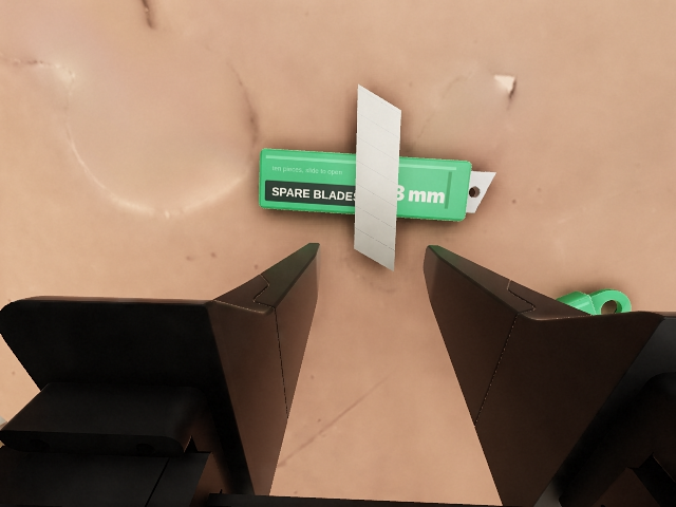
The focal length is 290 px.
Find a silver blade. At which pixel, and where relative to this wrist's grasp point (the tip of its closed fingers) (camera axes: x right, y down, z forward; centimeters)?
(369,151), offset (0.0, -4.5, 1.2)

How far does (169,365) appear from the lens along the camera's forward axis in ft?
0.13

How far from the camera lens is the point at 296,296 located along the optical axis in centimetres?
7.4

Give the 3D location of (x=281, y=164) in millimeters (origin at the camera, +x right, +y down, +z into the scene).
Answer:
(-25, -39, 126)

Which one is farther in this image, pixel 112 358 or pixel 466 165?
pixel 466 165

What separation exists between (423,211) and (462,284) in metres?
0.06

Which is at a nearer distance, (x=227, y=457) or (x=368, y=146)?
(x=227, y=457)

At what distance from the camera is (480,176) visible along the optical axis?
0.415 feet

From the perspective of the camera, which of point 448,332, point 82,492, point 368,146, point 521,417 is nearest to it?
point 82,492

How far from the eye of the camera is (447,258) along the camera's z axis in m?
0.09

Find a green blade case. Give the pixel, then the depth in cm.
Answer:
(318, 190), 12.8 cm

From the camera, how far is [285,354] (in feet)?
0.23

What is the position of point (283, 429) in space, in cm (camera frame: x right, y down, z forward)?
(-1.4, 4.4, 7.3)

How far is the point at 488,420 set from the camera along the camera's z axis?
0.07m

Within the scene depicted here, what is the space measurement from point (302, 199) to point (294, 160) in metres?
0.02

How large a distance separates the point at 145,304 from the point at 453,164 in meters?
0.12

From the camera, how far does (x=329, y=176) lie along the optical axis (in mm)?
127

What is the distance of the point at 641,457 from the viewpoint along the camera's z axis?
1.55 inches

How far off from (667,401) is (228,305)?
0.190ft
